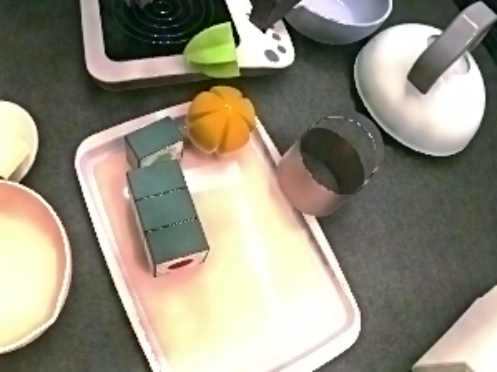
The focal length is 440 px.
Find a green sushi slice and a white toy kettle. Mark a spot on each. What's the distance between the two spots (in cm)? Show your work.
Green sushi slice: pixel (150, 210), depth ≈ 27.5 cm
White toy kettle: pixel (398, 67), depth ≈ 33.3 cm
Offset in the image plane ≈ 22.8 cm
Depth offset = 33.3 − 27.5 = 5.8 cm
Distance = √(offset in the image plane² + depth offset²) = √(22.8² + 5.8²) = 23.5 cm
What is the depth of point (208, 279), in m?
0.297
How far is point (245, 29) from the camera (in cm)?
35.9
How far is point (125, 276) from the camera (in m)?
0.291
